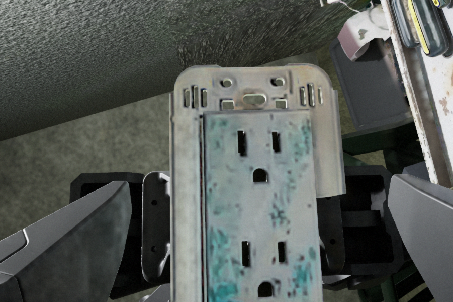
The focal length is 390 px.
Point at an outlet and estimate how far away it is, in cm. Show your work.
Position in the image: (249, 200)
Endpoints: (169, 199), (316, 198)
Apparent span = √((316 − 169)² + (199 − 198)²) = 147 px
Physical span ≈ 5.3 cm
Distance from the camera = focal length × physical span ÷ apparent span = 390 × 5.3 ÷ 147 = 14.1 cm
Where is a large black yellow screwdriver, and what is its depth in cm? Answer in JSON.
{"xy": [425, 20], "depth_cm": 37.4}
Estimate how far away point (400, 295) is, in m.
0.726
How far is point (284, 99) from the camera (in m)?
0.150
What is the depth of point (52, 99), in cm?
147.9
